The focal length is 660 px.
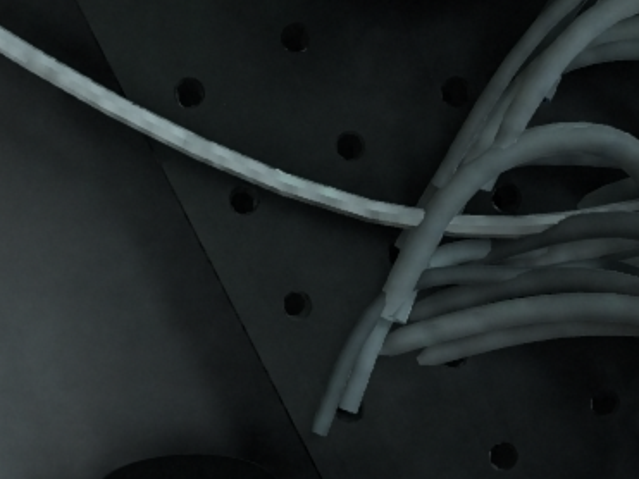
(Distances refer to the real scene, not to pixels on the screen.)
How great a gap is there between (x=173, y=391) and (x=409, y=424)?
55 millimetres

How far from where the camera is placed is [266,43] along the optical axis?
143 mm

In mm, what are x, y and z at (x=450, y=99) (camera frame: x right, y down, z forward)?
(29, -31, 158)

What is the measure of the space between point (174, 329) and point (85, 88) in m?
0.058

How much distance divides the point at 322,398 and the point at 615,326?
60 mm

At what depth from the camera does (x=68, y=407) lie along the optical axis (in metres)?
0.149

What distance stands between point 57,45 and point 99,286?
5.7cm

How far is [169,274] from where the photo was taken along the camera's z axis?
154 mm

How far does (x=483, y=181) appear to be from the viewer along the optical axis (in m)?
0.140

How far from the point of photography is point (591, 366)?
15.1 centimetres

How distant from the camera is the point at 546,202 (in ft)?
0.496

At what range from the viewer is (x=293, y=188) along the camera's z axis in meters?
0.138

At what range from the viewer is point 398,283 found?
0.460 ft

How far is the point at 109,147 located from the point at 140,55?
2.5cm

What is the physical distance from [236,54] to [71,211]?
0.052m

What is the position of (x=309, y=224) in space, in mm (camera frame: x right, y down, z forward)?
(-3, -3, 143)

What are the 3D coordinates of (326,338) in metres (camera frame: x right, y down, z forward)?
(0.001, 0.022, 0.143)

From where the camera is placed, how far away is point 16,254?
0.148 metres
